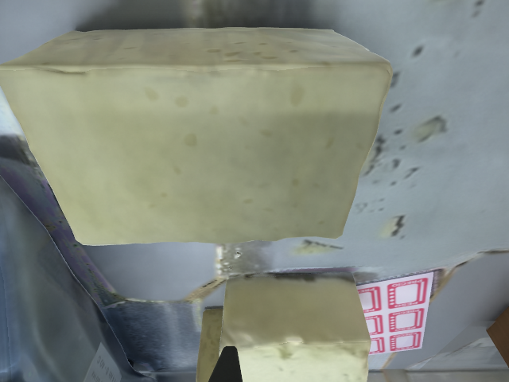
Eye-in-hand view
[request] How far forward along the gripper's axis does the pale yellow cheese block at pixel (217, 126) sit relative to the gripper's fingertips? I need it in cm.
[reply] 0.6 centimetres.
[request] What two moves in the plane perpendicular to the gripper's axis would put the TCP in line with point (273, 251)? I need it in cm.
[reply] Right by 2.4 centimetres, then down by 2.2 centimetres.
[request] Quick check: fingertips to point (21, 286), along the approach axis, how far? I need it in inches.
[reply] 1.5 inches.
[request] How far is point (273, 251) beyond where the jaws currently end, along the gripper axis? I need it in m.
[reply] 0.100 metres.
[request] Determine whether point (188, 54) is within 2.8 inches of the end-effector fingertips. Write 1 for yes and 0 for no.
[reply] 0
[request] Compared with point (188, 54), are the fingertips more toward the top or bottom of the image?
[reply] Bottom.
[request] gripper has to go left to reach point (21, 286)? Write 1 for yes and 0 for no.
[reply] 1
